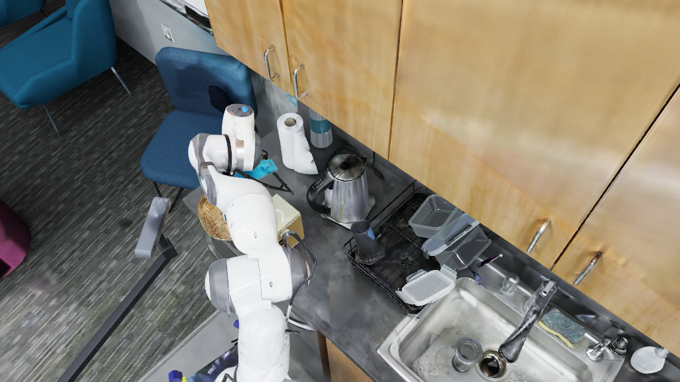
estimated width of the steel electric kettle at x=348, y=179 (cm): 20
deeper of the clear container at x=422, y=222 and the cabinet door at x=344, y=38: clear container
